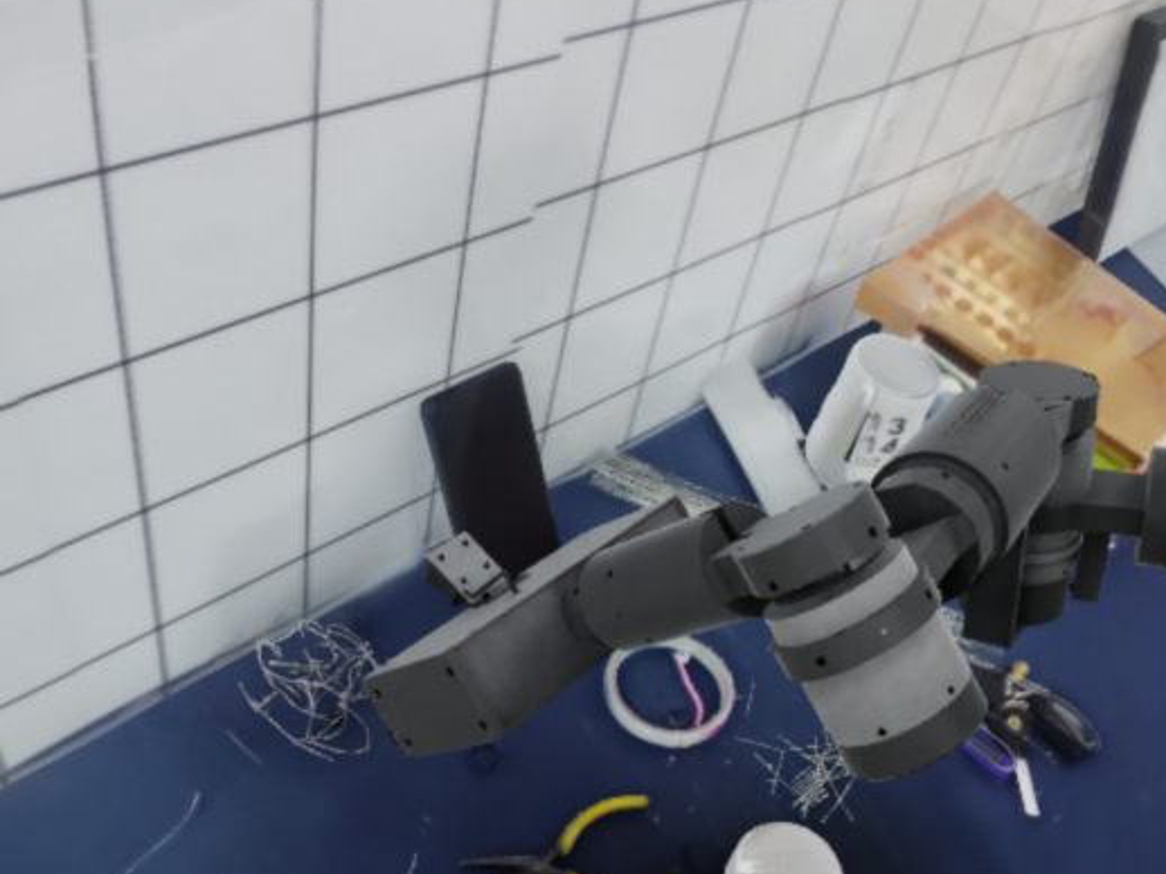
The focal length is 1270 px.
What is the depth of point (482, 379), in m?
0.803
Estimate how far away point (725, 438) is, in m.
1.041
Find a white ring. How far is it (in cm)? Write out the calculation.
Pixel: (696, 652)
Edge pixels: (607, 707), (733, 681)
Span in the image = √((733 - 607)² + (707 - 681)²) = 129 px
Physical span ≈ 9.1 cm
Depth = focal length × physical span / span in the image = 1270 × 9.1 / 129 = 89.6 cm
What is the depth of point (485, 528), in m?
0.836
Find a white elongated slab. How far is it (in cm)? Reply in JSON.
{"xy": [773, 451], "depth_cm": 104.5}
